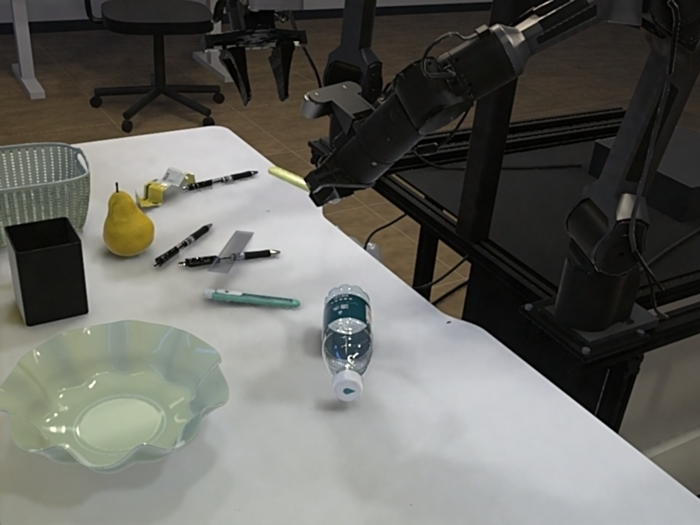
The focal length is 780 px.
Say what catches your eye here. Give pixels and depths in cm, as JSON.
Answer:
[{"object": "yellow pear", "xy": [128, 228], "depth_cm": 107.4}, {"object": "light green wavy dish", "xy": [98, 413], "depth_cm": 81.5}, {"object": "yellow knife", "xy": [293, 179], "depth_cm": 100.4}, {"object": "black pen holder", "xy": [48, 267], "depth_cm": 91.7}, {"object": "clear water bottle", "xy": [343, 317], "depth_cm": 90.5}]

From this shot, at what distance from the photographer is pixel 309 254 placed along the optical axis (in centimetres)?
115.0

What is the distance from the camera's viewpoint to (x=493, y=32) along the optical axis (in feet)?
2.557

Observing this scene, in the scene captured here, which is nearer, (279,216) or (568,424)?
(568,424)

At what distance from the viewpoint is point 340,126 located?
2.917 feet

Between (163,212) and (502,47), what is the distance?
653mm

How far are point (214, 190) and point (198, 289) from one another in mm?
315

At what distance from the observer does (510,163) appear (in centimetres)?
154.8

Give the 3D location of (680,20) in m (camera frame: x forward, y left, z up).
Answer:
(0.759, -0.321, 0.235)

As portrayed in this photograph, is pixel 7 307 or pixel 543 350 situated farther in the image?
pixel 543 350

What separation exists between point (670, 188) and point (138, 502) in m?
1.053

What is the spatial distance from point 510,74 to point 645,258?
1.885ft

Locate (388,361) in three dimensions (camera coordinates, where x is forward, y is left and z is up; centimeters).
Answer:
(93.7, -4.6, -11.9)

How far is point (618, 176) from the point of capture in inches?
34.58

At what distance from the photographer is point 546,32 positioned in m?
0.777

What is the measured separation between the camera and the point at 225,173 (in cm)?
138.0

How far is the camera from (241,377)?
891 millimetres

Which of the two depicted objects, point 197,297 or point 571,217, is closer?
point 571,217
